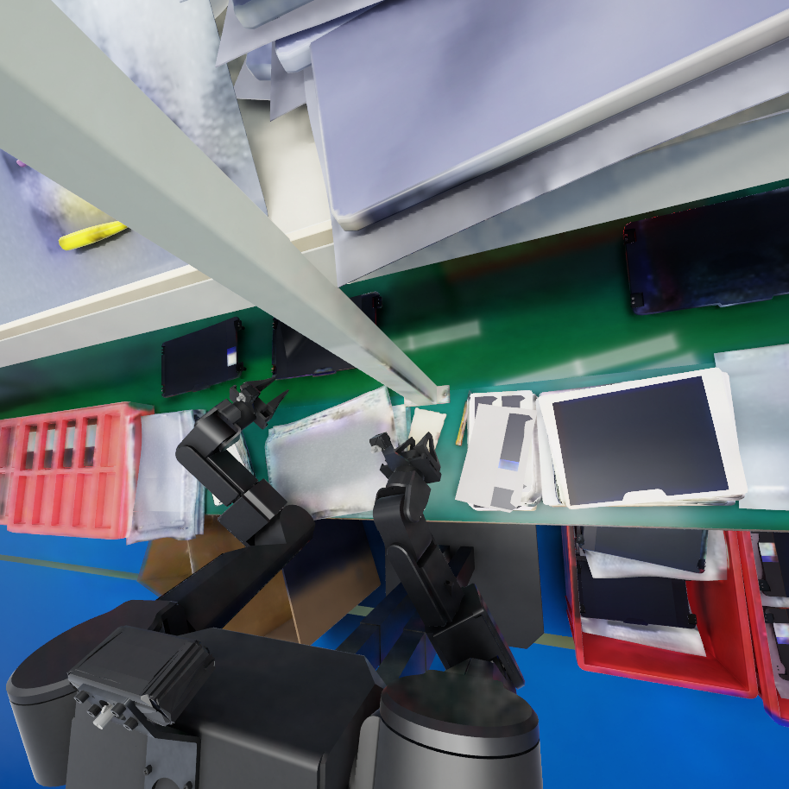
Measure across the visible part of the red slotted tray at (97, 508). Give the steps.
Physical size ~ 42.8 cm
Edge pixels: (72, 536), (88, 406)
Size in pixels = sqrt((88 - 72)**2 + (536 - 406)**2) = 131 px
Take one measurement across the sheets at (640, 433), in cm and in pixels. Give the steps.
Physical size ~ 21.4 cm
Edge pixels: (633, 380), (651, 502)
Size in pixels = sqrt((651 - 633)**2 + (502 - 380)**2) = 123 px
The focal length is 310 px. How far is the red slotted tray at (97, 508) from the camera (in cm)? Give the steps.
Depth = focal length * physical size / size in pixels = 310 * 42.8 / 131 = 101.3 cm
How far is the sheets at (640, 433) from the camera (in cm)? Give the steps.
Depth = focal length * physical size / size in pixels = 310 * 21.4 / 123 = 53.9 cm
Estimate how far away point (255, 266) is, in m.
0.230
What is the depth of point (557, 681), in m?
1.275
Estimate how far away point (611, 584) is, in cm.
110.3
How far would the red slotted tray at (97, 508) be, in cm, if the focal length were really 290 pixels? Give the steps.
Depth = focal length * physical size / size in pixels = 290 * 42.8 / 131 = 94.7 cm
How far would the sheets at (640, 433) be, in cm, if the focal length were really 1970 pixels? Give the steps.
Depth = focal length * physical size / size in pixels = 1970 * 21.4 / 123 = 342.7 cm
